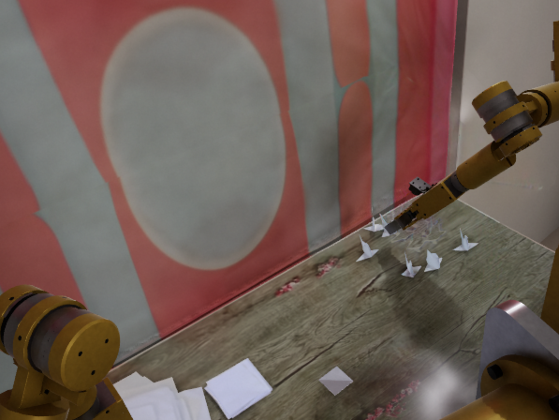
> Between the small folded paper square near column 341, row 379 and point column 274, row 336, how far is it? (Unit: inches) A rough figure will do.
Looks like 6 inches.
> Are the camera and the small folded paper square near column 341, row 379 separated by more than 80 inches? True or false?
false
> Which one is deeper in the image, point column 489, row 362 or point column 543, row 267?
Point column 543, row 267 is more distant.
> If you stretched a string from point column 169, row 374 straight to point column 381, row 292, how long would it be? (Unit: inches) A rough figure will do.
Around 18 inches, point to point.
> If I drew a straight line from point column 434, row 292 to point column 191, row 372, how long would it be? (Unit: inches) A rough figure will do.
Approximately 20 inches.
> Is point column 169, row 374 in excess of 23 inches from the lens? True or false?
true
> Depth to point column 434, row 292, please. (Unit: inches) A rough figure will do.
Approximately 44 inches.
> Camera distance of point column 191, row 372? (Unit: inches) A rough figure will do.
Its depth is about 41 inches.
